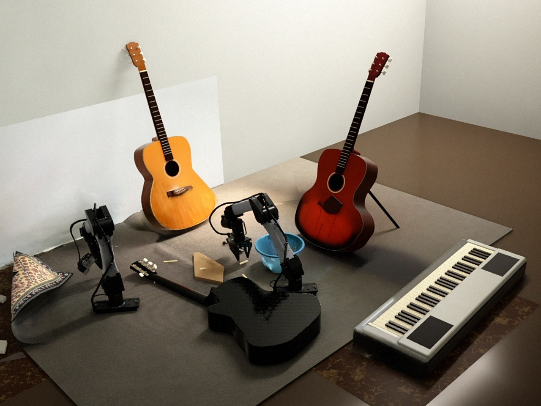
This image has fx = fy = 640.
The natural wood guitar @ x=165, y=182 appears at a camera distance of 337 cm.
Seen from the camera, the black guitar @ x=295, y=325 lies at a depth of 252 cm.
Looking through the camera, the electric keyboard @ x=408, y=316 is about 256 cm away.
